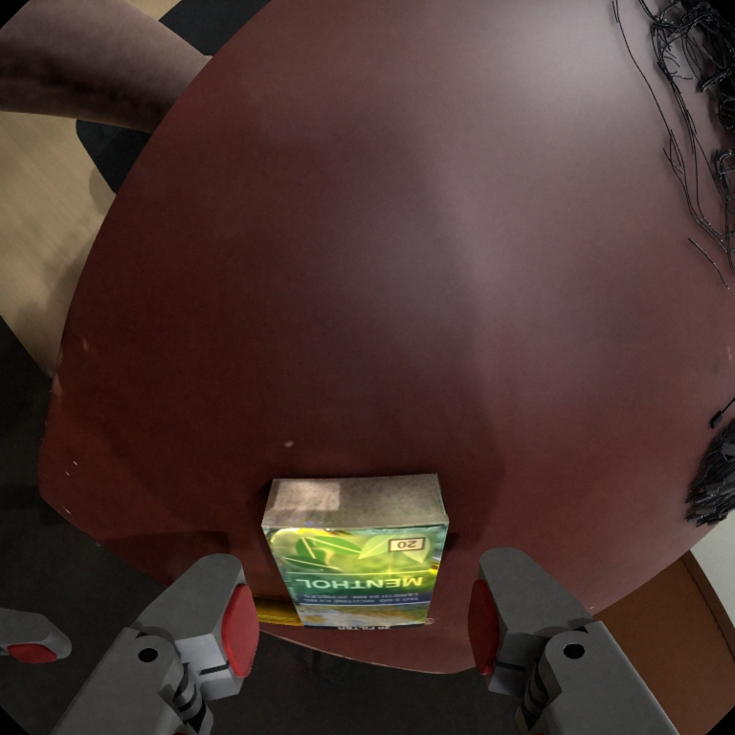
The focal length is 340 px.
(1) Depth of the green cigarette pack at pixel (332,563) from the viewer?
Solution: Around 10.8 centimeters.
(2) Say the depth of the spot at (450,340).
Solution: 9.7 centimeters or so.
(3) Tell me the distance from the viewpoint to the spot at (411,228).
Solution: About 8.3 centimeters from the camera.
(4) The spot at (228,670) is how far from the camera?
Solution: The camera is 7.1 centimeters from the spot at (228,670).
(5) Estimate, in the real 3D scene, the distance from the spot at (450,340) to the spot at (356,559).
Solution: Approximately 8.0 centimeters.
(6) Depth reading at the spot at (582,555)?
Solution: It's 15.8 centimeters away.
